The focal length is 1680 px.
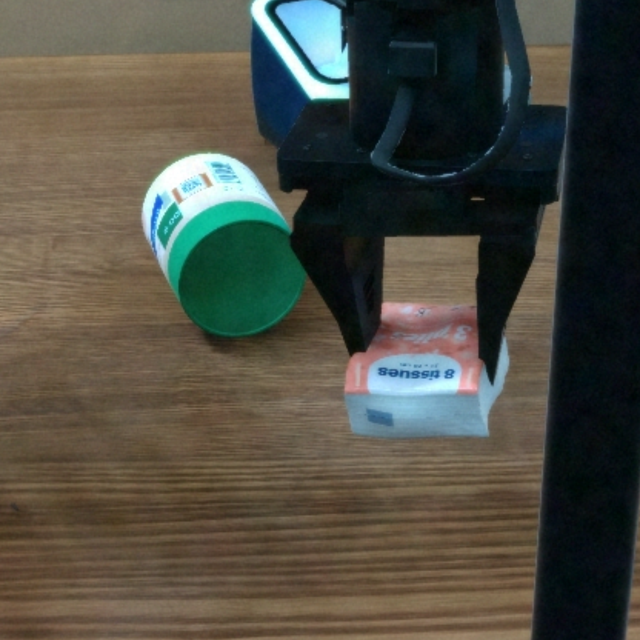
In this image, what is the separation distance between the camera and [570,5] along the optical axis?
3.907 ft

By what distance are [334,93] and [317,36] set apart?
81 mm

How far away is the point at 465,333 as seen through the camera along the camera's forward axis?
0.658 metres

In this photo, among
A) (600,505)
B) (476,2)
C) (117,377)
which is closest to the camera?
(600,505)

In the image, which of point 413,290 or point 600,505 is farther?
point 413,290

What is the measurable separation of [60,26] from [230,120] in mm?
171

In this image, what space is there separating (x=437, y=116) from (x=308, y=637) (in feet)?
0.658

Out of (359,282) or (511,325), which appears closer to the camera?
(359,282)

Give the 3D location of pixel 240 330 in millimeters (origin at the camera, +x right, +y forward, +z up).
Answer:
(-39, 823, -5)

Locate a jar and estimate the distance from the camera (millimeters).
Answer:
(171, 211), 825 millimeters

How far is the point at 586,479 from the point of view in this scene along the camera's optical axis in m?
0.405

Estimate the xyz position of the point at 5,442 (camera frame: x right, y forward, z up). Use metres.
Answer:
(-0.139, 0.742, -0.054)

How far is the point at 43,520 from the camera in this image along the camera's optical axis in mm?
692

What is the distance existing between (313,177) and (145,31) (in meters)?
0.592

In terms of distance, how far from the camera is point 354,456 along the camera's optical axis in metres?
0.737

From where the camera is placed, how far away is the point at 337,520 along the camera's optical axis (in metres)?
0.695

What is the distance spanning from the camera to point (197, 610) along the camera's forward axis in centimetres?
64.3

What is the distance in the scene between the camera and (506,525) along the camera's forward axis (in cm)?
69.4
